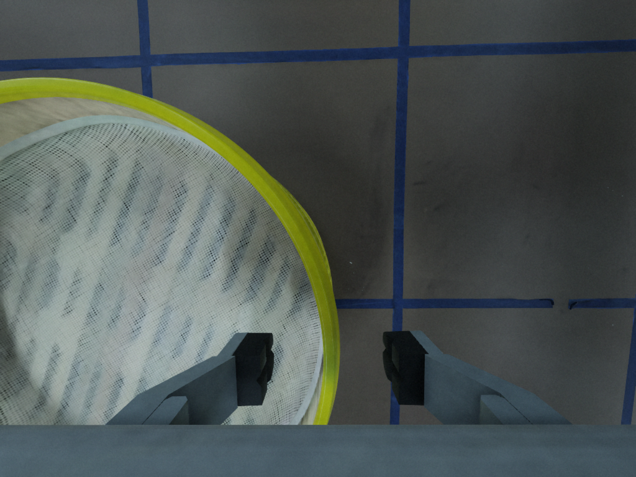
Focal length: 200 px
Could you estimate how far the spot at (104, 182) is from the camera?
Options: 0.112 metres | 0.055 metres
0.112 metres
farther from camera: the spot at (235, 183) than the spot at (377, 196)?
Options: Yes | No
No
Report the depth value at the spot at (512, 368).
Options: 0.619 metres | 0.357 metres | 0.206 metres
0.206 metres
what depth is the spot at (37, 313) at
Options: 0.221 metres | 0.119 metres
0.119 metres
